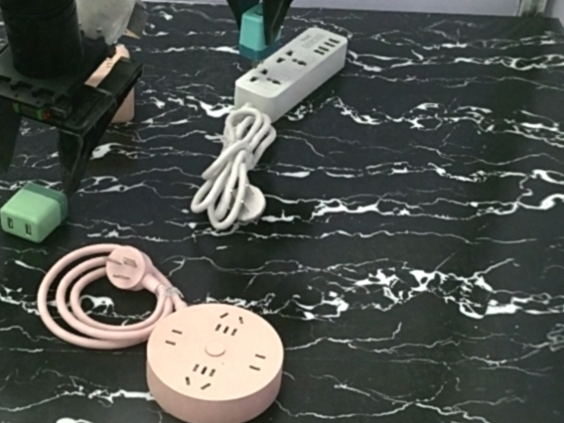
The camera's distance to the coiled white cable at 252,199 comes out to 92 cm.
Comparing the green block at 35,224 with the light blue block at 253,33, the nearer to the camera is the green block.
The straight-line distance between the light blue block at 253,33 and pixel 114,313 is 34 cm.
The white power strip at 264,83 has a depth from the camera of 107 cm.
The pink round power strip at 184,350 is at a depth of 77 cm.
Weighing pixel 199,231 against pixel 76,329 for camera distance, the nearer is pixel 76,329.
